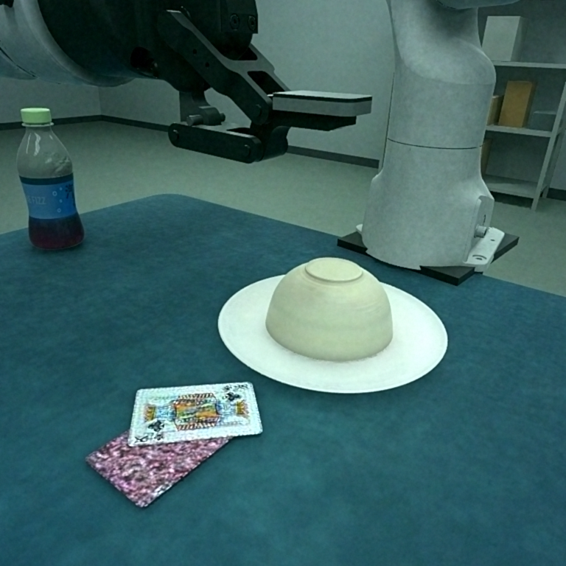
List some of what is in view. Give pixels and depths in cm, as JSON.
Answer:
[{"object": "white plate", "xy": [416, 320], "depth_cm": 44.8}, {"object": "soda bottle", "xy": [52, 197], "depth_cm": 56.5}, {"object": "upturned bowl", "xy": [344, 299], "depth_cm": 38.4}, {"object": "face-down playing card", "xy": [173, 460], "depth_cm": 29.7}]

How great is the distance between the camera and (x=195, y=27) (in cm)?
21.4

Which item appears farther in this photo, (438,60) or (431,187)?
(431,187)

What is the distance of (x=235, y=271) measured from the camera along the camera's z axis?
560mm

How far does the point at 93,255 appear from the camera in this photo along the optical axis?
58.7 centimetres

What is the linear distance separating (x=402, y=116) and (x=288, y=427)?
0.377 m

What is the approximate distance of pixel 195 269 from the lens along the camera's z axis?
1.842 feet

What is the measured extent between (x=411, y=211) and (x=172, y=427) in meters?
0.375

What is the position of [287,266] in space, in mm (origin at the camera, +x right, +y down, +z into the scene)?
(6, -20, 579)

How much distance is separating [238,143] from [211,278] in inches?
12.93

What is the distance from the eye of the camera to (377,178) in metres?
0.615

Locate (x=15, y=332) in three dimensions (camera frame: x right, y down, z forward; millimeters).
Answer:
(-237, 44, 425)

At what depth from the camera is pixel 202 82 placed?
0.242m

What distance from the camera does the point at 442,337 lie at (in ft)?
1.358

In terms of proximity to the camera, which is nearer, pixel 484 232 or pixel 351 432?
pixel 351 432

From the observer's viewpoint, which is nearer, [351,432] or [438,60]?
[351,432]

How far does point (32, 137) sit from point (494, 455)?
0.556 metres

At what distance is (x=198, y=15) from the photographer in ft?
0.696
